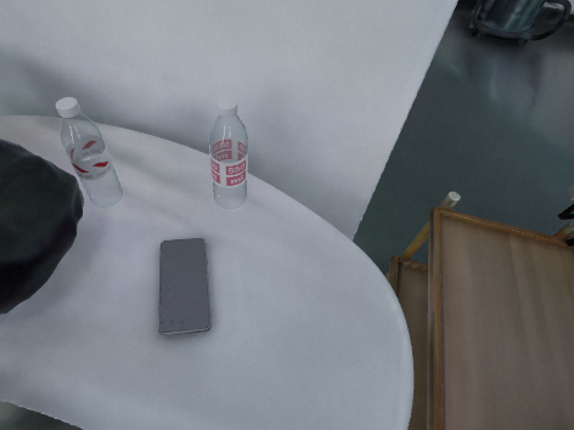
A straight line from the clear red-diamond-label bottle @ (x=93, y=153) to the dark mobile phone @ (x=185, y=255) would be twenty-two centimetres long.
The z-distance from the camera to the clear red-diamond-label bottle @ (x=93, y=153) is fifty-four centimetres.
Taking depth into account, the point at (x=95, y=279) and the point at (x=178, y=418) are twenty-five centimetres apart.
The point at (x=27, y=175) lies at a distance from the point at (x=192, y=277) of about twenty-seven centimetres.
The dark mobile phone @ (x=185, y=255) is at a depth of fifty-nine centimetres.
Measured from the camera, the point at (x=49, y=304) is fifty-two centimetres away.
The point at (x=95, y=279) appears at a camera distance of fifty-five centimetres.
